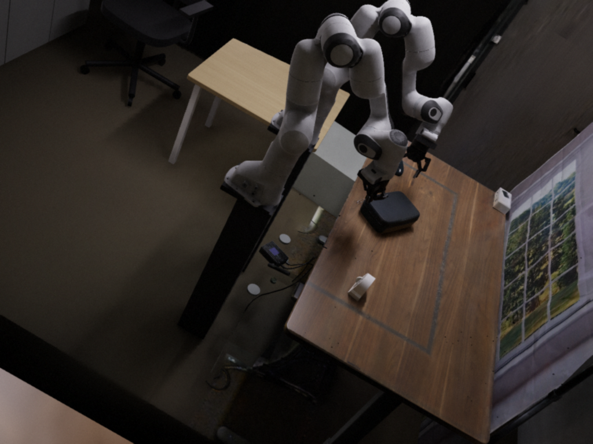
Query: What depth would a depth sensor at the camera report for pixel (574, 231)?
Result: about 2.15m
Query: How far is the white timer located at (357, 289) from the dark grey zip case located at (394, 210)?
Result: about 0.49m
Query: Estimate the camera's range to the white timer located at (357, 289).
Result: about 2.00m
Query: What's the range from the camera to the dark grey zip case located at (394, 210)?
Result: about 2.35m
Query: i need the depth for the white small box located at (503, 202)
Result: about 2.82m
Query: distance from camera to pixel (467, 411)?
Result: about 1.88m
Query: How far is the white small box located at (503, 202) from pixel (164, 126)?
Result: about 2.07m
Query: What's the camera's distance to pixel (164, 126)?
Result: about 3.64m
